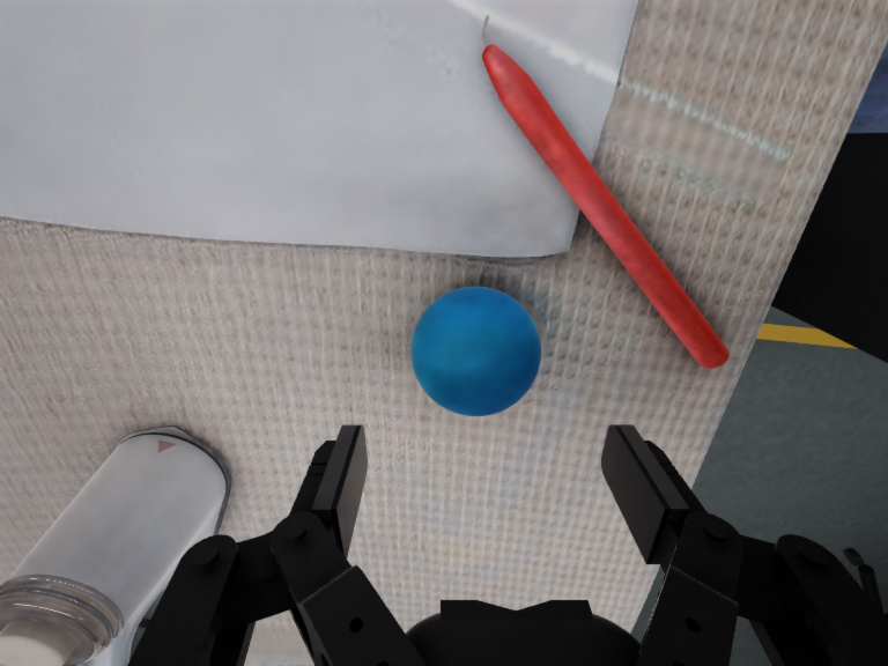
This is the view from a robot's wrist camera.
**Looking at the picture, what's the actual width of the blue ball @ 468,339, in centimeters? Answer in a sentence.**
In reality, the blue ball @ 468,339 is 6.0 cm wide.

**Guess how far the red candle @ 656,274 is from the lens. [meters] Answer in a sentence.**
The range from the camera to the red candle @ 656,274 is 0.194 m.

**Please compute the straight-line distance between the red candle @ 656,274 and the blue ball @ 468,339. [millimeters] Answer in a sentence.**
The red candle @ 656,274 and the blue ball @ 468,339 are 103 mm apart.

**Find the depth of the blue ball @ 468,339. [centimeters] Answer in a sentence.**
The z-distance from the camera to the blue ball @ 468,339 is 16.6 cm.

